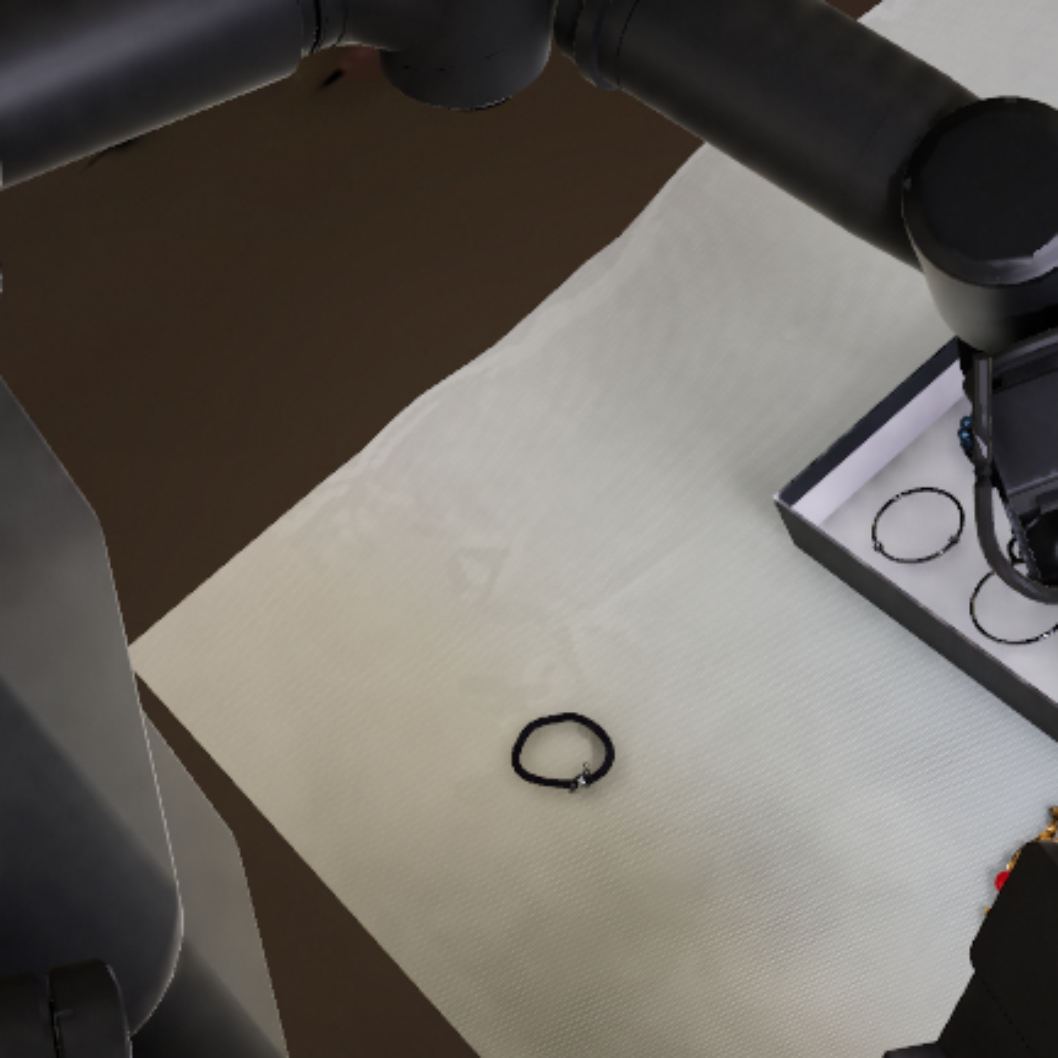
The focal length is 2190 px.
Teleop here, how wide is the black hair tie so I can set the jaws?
42 mm

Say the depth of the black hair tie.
1157 mm

